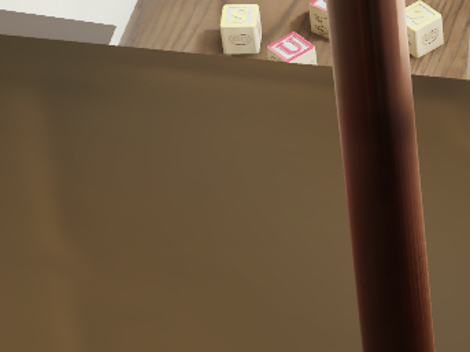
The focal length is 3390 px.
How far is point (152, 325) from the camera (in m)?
2.042
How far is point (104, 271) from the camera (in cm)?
202.2
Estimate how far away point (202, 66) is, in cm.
190.4
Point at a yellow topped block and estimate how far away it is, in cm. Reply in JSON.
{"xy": [236, 28], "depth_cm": 284.0}
